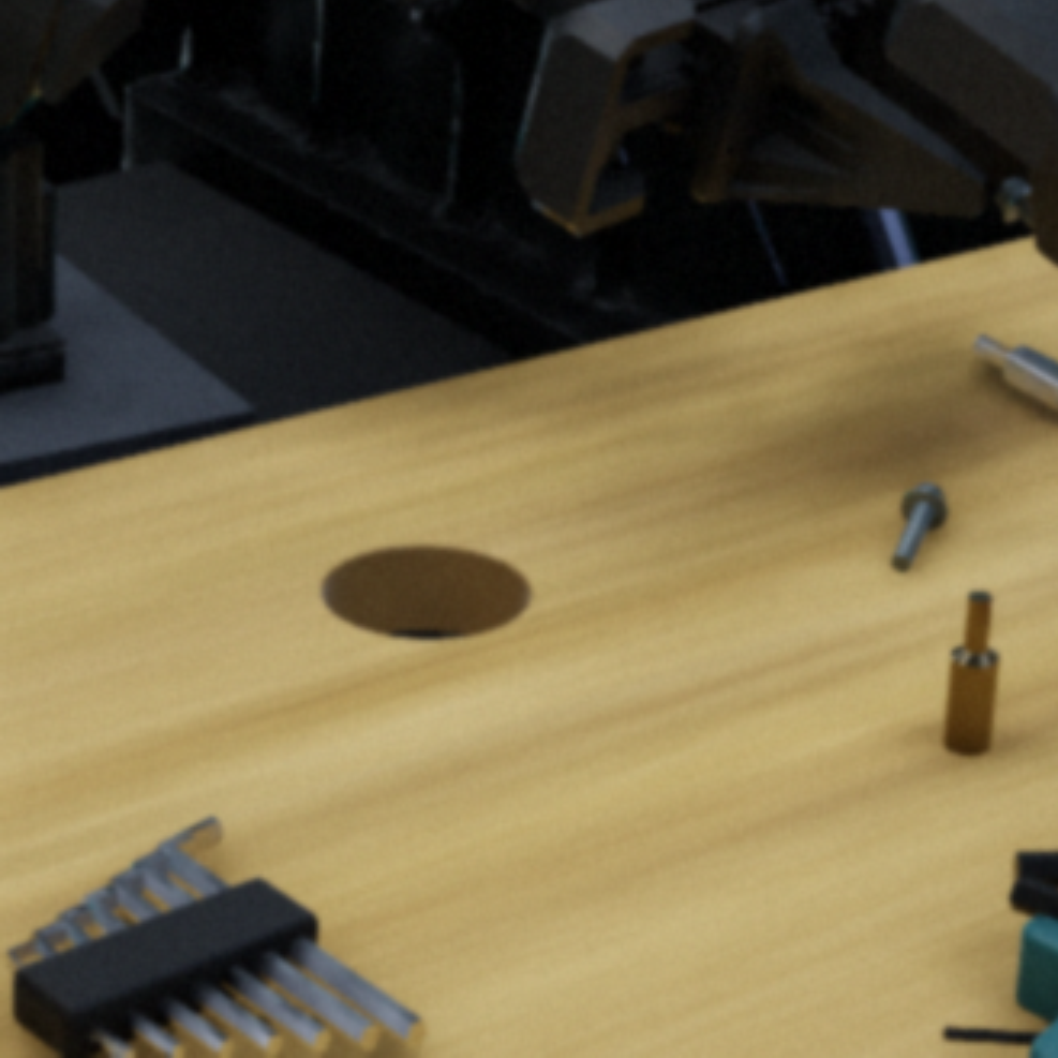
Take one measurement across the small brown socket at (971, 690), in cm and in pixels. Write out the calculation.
True size ≈ 4.2 cm
Edges: (966, 755), (981, 592)
Apparent size = sqrt((981 - 966)^2 + (755 - 592)^2) = 164 px
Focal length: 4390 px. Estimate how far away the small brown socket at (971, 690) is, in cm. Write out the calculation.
Depth = focal length * true size / apparent size = 4390 * 4.2 / 164 = 112.4 cm
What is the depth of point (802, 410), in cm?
124.9
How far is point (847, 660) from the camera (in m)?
1.107
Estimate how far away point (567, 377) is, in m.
1.256
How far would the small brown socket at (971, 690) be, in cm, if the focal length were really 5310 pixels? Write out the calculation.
Depth = focal length * true size / apparent size = 5310 * 4.2 / 164 = 136.0 cm
